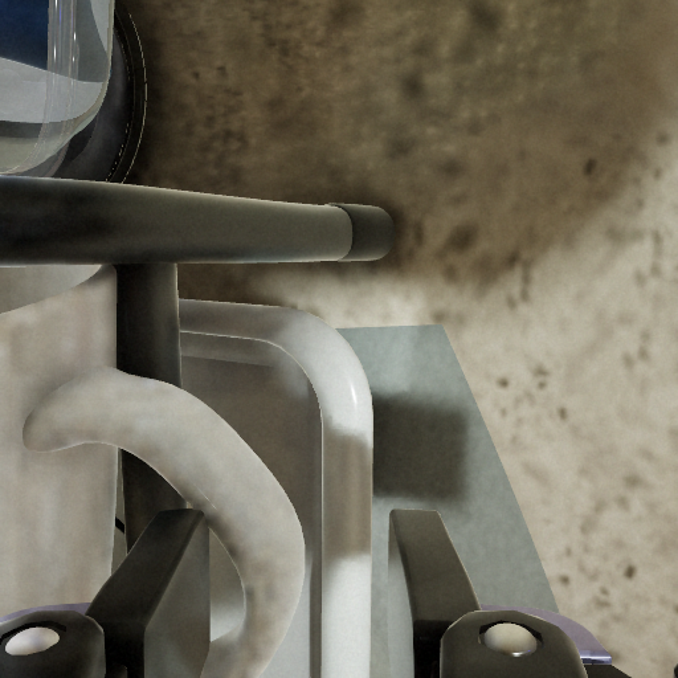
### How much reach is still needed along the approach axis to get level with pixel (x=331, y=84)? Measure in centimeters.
10.2 cm.

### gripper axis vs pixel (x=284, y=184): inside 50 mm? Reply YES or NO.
NO.

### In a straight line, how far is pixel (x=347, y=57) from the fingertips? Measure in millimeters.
144 mm.

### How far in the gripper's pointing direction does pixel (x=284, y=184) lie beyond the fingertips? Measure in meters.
0.111 m.

